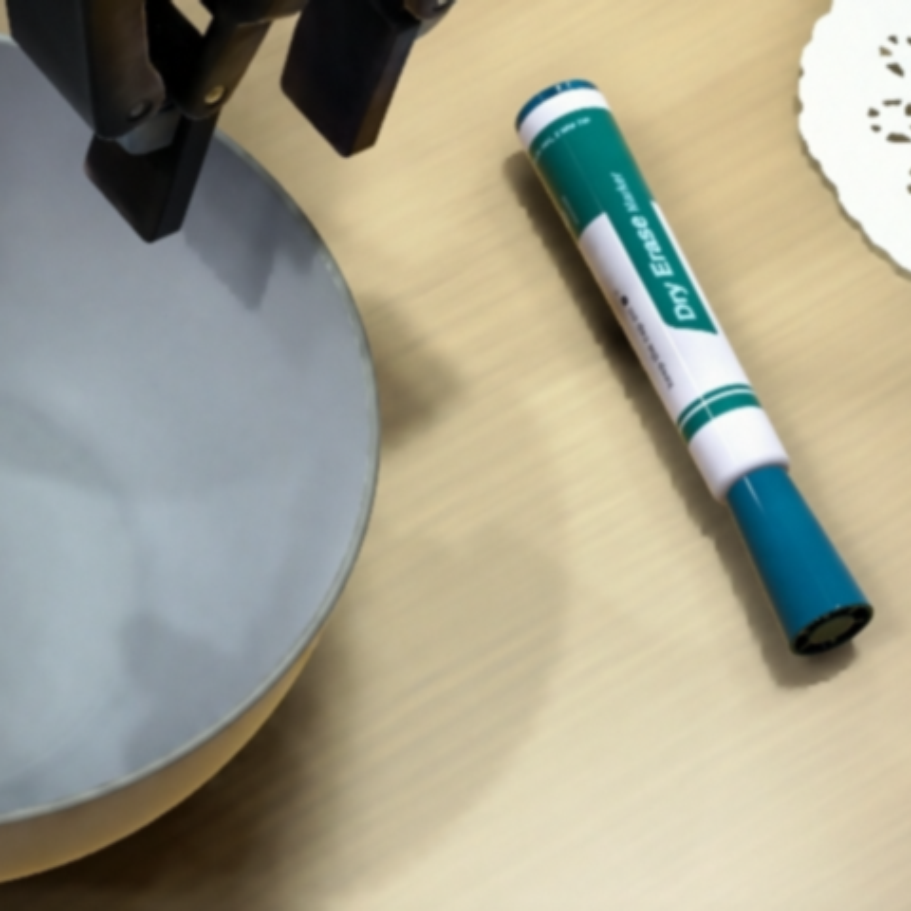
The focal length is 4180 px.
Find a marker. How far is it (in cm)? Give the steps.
Pixel: (583, 122)
Edge pixels: (612, 309), (690, 268)
Apparent size = √((690 − 612)² + (309 − 268)²) = 88 px
Real size ≈ 1.8 cm
Distance = focal length × real size / apparent size = 4180 × 1.8 / 88 = 85.5 cm
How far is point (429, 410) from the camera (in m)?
0.83
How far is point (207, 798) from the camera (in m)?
0.78
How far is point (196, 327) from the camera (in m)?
0.81
